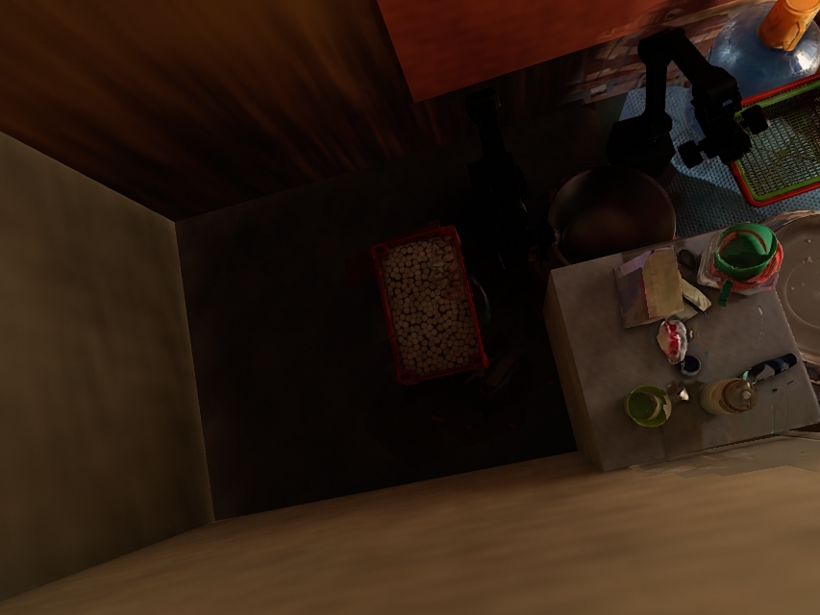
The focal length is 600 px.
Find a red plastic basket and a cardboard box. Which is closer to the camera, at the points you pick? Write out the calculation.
Red plastic basket: at (735, 172), depth ≈ 139.6 cm
Cardboard box: at (653, 295), depth ≈ 116.7 cm
Depths: 116.7 < 139.6
Closer: cardboard box
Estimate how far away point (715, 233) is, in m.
1.17
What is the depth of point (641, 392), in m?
1.24
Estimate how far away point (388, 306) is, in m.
1.75
